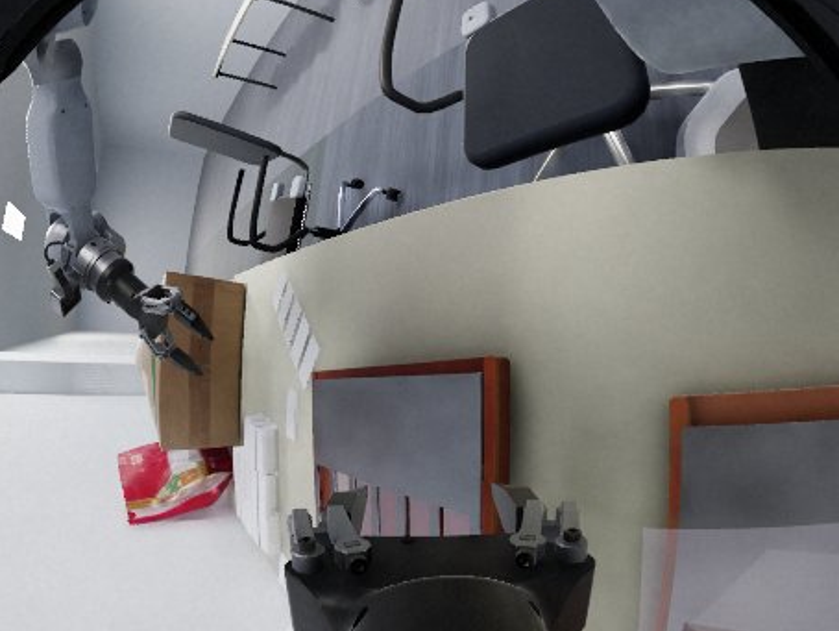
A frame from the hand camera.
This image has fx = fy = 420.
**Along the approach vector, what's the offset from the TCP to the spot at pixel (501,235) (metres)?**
About 0.076 m along the axis.

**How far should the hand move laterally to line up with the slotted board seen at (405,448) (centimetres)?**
1.6 cm left, roughly.

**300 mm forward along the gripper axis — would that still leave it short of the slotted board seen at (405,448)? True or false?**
False

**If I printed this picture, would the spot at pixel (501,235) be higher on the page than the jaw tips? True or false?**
True.

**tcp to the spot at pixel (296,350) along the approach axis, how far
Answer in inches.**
I'd say 15.2 in.

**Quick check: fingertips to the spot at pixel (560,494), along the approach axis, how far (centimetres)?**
Approximately 2.6 cm.

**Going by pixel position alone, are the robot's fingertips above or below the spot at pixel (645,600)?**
In the frame, the robot's fingertips are above the spot at pixel (645,600).

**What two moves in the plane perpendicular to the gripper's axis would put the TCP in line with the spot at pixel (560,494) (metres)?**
Move the gripper 0.086 m right and 0.016 m down.

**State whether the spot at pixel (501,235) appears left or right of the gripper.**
right

